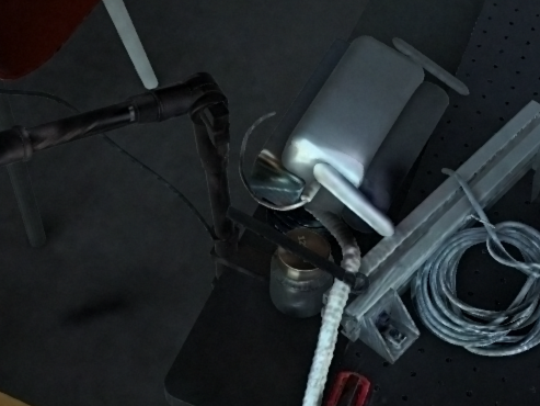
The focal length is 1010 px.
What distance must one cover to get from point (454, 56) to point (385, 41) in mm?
81

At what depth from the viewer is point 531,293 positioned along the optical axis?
93.4 centimetres

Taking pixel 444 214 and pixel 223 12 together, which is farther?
pixel 223 12

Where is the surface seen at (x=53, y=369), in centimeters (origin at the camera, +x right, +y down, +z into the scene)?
(-38.8, 29.7, 179.5)

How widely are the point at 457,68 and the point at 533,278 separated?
0.311 metres

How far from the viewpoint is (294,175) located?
0.963 metres

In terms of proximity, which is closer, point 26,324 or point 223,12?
point 26,324

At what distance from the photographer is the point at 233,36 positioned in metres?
2.334

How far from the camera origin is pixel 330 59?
104.7 cm

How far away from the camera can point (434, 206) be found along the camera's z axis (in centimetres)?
96.2

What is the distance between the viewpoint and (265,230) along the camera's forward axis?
869 mm

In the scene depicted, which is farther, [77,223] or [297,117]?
[77,223]

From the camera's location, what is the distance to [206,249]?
6.437 feet

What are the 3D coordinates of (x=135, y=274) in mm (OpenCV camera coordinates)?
(-258, 137, 1923)

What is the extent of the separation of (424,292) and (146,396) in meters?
0.954

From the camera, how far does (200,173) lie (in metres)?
2.079

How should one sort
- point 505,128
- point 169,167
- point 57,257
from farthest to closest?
point 169,167 > point 57,257 > point 505,128

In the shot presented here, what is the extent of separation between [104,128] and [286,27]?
5.401 feet

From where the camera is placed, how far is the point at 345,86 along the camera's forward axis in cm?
98.9

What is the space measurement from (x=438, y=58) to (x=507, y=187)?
0.700 ft

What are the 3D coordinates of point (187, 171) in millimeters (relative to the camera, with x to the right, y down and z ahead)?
(-170, -65, 2082)

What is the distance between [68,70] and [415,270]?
1492 mm

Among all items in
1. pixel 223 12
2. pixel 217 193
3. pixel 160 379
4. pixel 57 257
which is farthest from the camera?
pixel 223 12
